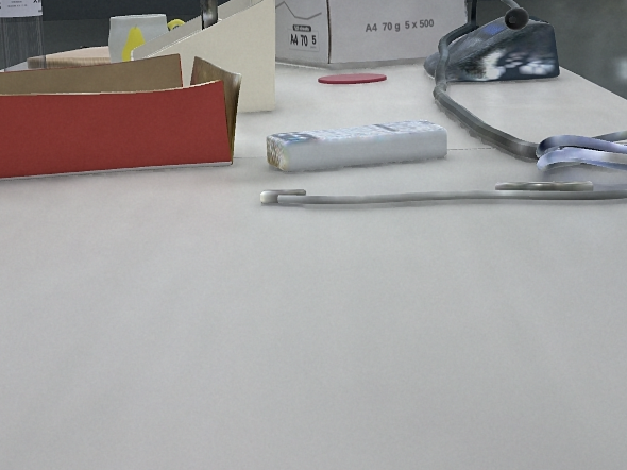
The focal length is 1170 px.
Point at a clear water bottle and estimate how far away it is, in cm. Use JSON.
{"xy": [27, 19], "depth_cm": 176.4}
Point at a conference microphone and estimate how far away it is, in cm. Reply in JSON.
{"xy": [480, 59], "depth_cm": 144.9}
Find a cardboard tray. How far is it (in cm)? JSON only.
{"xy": [183, 126], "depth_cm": 94.1}
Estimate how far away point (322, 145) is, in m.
0.900
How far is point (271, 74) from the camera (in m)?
1.271
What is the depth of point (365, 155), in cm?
91.2
